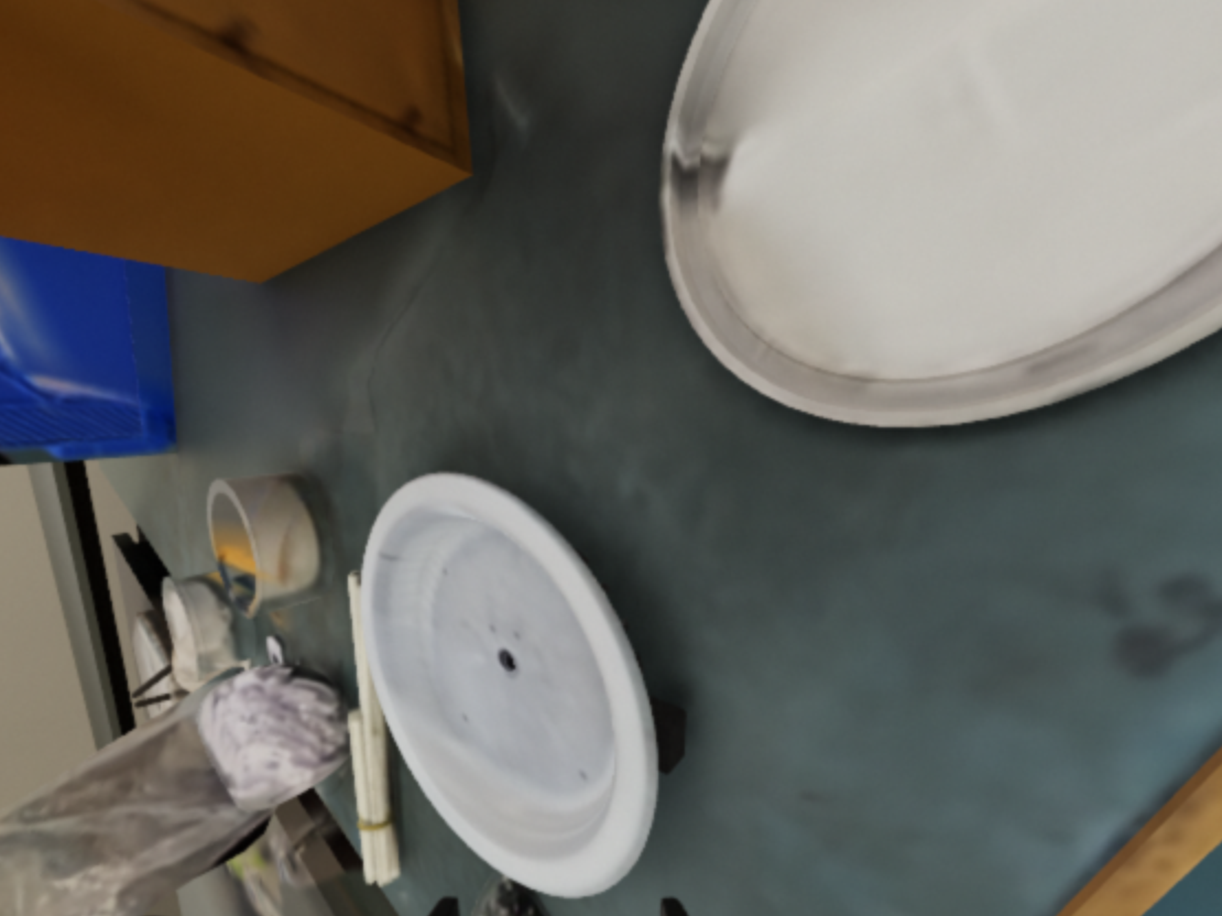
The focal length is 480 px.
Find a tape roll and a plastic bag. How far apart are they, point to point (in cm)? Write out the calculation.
Tape roll: pixel (271, 564), depth ~ 28.4 cm
Plastic bag: pixel (252, 740), depth ~ 31.1 cm
Difference in the image plane ~ 12.0 cm
Depth difference = 31.1 - 28.4 = 2.7 cm
Total distance = sqrt(difference in the image plane**2 + depth difference**2) = sqrt(12.0**2 + 2.7**2) = 12.3 cm
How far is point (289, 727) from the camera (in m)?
0.32
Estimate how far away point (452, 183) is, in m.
0.18
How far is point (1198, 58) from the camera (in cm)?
7.4
